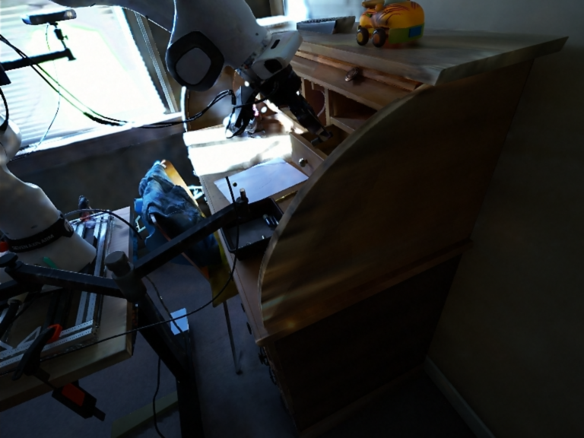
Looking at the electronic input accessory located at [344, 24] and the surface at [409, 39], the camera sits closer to the surface at [409, 39].
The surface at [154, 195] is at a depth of 39 inches.
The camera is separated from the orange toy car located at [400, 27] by 19 inches.
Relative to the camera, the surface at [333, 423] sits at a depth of 42 inches.
